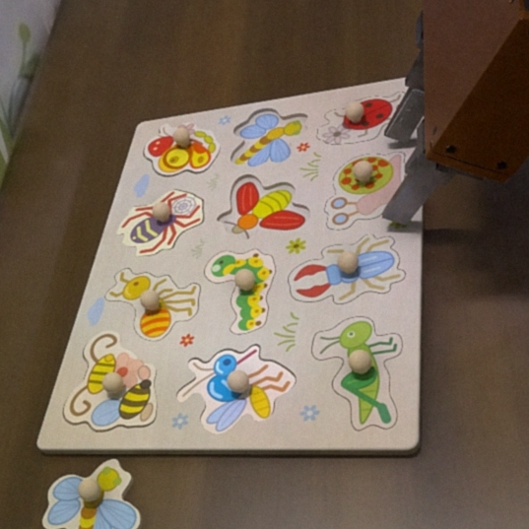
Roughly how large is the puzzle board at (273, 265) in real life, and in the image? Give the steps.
Physical size: about 22.3 cm
Edge pixels: (92, 265), (422, 266)
Size in the image = sqrt((422 - 92)^2 + (266 - 265)^2) = 330 px
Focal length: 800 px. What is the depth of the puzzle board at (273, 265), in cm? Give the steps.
Depth = focal length * physical size / size in the image = 800 * 22.3 / 330 = 54.1 cm
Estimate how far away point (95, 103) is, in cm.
70.0
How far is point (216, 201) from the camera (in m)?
0.56
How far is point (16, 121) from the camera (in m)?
0.76
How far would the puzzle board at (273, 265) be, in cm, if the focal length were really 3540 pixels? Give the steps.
Depth = focal length * physical size / size in the image = 3540 * 22.3 / 330 = 239.2 cm
